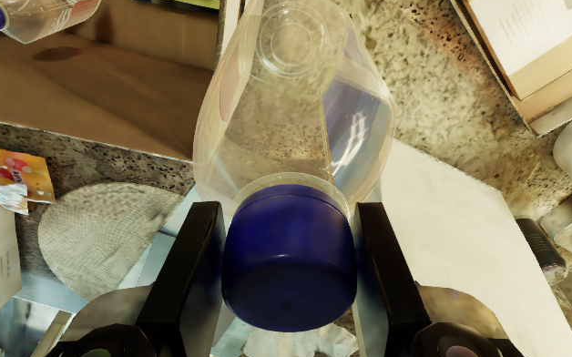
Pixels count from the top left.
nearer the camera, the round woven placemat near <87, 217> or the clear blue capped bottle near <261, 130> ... the clear blue capped bottle
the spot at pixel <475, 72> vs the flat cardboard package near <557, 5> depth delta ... 9 centimetres
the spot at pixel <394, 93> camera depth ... 54 centimetres
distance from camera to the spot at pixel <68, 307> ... 74 centimetres
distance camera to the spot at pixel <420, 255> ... 33 centimetres
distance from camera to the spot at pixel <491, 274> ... 36 centimetres
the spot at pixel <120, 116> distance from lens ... 36 centimetres
